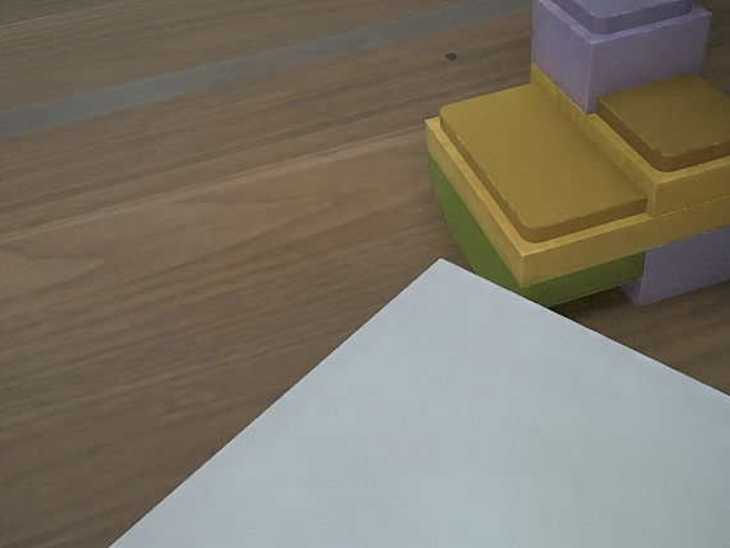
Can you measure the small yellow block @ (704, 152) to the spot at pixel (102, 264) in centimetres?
17 cm
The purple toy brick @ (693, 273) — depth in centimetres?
20 cm
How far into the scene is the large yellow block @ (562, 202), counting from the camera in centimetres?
19 cm
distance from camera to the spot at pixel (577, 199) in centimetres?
19 cm
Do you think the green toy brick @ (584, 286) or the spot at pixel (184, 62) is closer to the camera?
The green toy brick @ (584, 286)
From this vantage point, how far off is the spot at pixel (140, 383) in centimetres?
20 cm
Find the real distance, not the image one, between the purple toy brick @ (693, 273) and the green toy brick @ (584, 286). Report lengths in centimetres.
3 cm
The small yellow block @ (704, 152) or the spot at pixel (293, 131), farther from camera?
The spot at pixel (293, 131)
